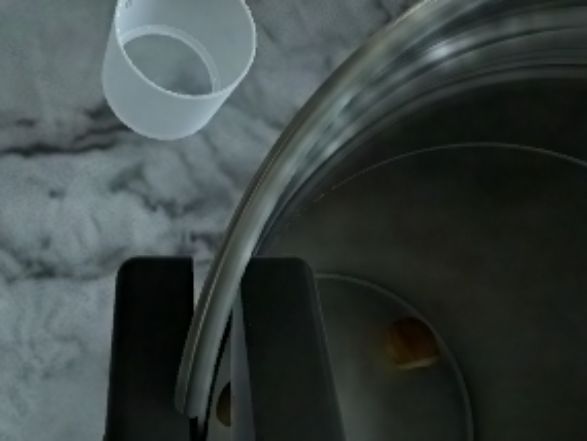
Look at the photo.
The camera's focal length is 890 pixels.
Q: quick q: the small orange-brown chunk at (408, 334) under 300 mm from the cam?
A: yes
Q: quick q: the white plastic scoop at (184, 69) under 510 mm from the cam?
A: yes
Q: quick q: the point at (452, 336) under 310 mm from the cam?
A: yes
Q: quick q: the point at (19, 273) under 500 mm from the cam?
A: yes
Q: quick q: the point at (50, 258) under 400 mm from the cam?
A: yes
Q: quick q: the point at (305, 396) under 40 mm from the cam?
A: no
